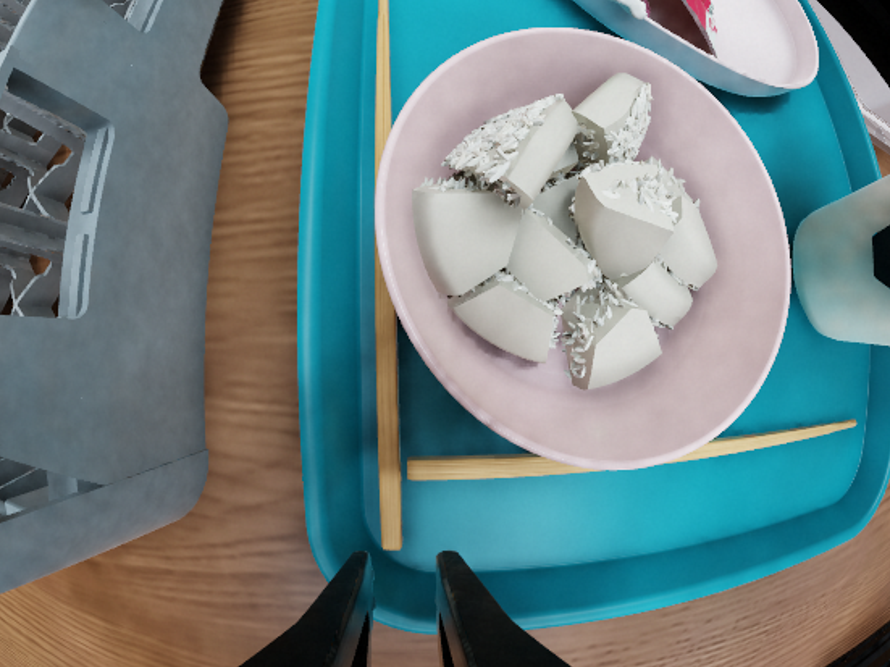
Is pixel [735, 381] at a distance of less than 20 cm from the tips of the gripper fingers? -> yes
How distant is pixel [306, 306] from the gripper fingertips? Give it in centimeters. -> 7.7 cm
sideways offset pixel [462, 55] vs gripper
Give it in centimeters. -> 1.5 cm to the right
tcp to pixel [462, 55] along the approach axis, how far
Give it in centimeters. -> 3.1 cm
For the gripper to line up with pixel [462, 55], what vertical move in the gripper's own frame is needed? Give it in centimeters. -> 12.3 cm up
